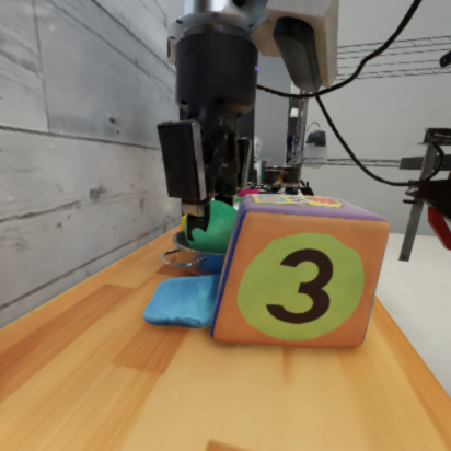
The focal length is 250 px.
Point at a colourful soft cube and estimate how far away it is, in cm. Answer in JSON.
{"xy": [292, 287], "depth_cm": 13.4}
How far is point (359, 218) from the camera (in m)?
0.129
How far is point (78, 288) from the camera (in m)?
0.204
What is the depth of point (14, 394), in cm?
11.2
